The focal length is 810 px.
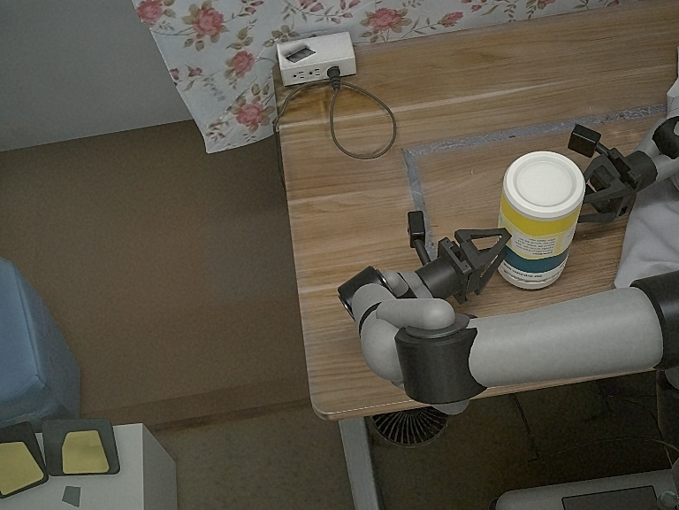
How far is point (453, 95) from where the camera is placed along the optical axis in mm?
1486

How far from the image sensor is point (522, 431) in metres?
2.04

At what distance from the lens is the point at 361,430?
80.21 inches

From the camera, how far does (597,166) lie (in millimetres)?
1188

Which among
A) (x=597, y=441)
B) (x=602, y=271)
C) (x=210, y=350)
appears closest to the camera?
(x=602, y=271)

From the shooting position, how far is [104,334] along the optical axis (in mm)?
2273

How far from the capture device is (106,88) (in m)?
2.49

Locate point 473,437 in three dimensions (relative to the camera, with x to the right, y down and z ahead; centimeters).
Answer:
(33.5, 45.7, 203.8)

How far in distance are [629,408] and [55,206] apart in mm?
1760

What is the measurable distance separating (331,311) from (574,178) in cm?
41.9

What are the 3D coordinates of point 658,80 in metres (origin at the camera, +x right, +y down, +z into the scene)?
(0.574, -0.315, 1.466)

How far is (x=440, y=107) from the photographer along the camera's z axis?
1473 millimetres

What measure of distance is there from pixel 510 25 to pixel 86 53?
1339 millimetres

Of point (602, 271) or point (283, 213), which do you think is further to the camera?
point (283, 213)

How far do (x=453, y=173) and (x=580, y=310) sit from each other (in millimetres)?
671

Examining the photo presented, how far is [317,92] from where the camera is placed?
151.5 centimetres

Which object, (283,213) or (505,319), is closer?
(505,319)
